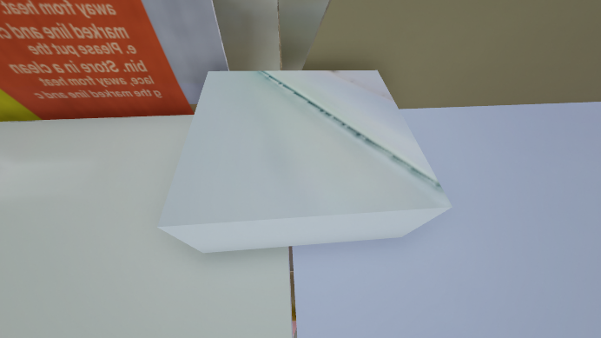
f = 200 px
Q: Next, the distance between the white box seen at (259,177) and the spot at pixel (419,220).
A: 6.0 cm
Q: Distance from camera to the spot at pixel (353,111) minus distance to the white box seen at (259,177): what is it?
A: 2.0 cm
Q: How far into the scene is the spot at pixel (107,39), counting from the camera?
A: 10.2 cm
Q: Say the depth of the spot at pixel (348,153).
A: 7.4 cm
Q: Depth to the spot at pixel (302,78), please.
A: 10.0 cm
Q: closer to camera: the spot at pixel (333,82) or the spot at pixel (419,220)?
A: the spot at pixel (419,220)
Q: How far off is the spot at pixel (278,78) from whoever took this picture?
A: 9.9 cm
